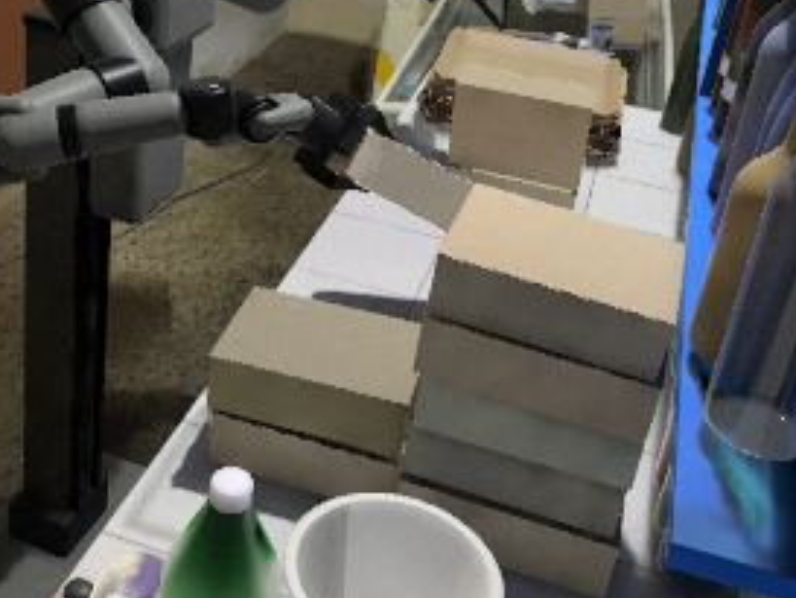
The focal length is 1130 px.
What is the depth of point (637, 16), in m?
3.078
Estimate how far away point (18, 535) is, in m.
2.102
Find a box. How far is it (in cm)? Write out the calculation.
Location: (578, 263)
Edges: (443, 244), (676, 315)
Apparent size = √((676 - 443)² + (315 - 244)²) = 244 px
Actual size ≈ 21.8 cm
Distance = focal length · actual size / apparent size = 1130 · 21.8 / 244 = 101.0 cm
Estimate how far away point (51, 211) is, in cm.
182.7
